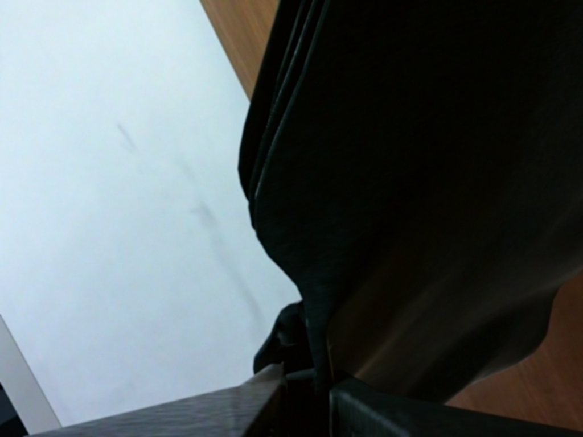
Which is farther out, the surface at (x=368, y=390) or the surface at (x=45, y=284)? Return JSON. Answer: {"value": "surface at (x=45, y=284)"}
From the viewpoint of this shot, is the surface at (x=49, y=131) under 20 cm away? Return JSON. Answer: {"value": false}
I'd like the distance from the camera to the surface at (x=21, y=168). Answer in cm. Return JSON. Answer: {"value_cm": 51.4}
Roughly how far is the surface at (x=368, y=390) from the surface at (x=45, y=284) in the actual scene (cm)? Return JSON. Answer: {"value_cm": 50.1}
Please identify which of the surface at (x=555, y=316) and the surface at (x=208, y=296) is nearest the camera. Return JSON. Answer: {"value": "surface at (x=555, y=316)"}
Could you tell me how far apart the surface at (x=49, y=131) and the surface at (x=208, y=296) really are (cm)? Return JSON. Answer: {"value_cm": 25.3}
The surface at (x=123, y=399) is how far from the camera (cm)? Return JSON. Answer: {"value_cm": 52.2}
